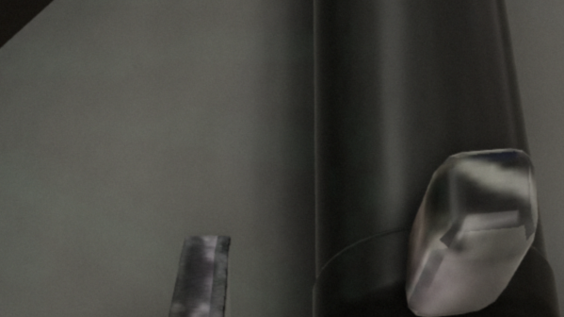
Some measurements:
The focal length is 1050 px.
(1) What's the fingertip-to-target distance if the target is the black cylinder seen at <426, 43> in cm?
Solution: 4 cm away.
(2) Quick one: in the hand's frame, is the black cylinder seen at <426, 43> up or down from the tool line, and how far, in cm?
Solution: The gripper should go 3 cm up.
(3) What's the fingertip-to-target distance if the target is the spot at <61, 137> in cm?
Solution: 10 cm away.
